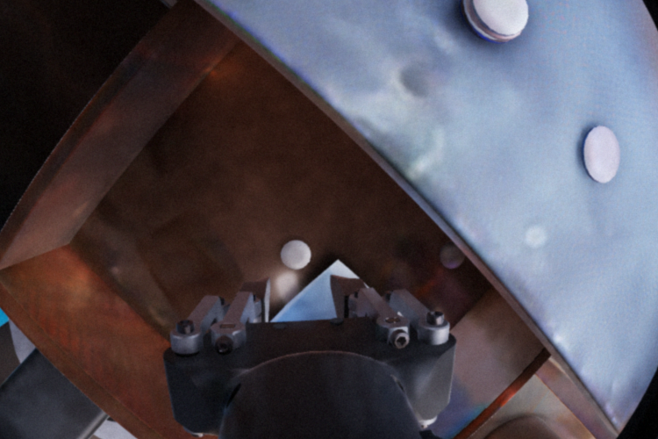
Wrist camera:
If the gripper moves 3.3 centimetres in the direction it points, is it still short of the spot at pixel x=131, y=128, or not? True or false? true
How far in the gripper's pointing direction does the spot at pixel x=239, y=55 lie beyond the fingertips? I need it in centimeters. 9.9 centimetres
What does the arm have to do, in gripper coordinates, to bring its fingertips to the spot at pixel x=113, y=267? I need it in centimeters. left by 16.1 centimetres, down by 2.2 centimetres, forward by 9.9 centimetres
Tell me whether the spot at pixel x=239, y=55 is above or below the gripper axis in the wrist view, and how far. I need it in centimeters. up by 15.7 centimetres
